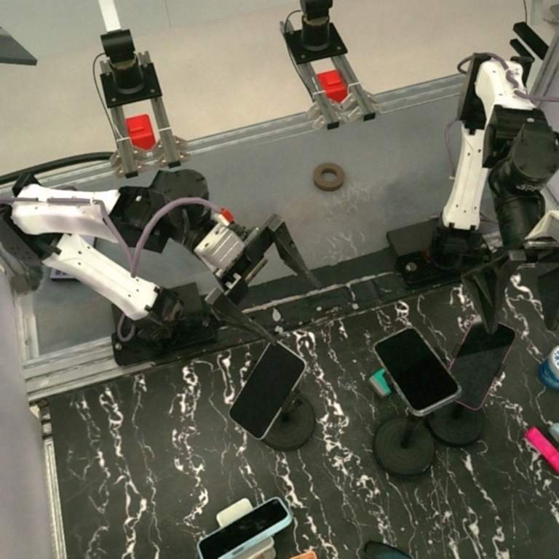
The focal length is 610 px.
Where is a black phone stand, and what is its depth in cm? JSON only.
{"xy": [295, 408], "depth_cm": 100.5}
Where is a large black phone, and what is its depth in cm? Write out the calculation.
Pixel: (406, 359)
Endpoints: (393, 385), (438, 356)
Apparent size = √((438 - 393)² + (385 - 356)²) = 54 px
Actual size ≈ 7.7 cm
Depth = focal length · actual size / apparent size = 610 · 7.7 / 54 = 87.0 cm
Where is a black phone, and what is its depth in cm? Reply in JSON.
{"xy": [258, 525], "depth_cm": 96.2}
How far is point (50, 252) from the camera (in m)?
0.975
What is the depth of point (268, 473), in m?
1.100
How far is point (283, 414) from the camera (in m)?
1.086
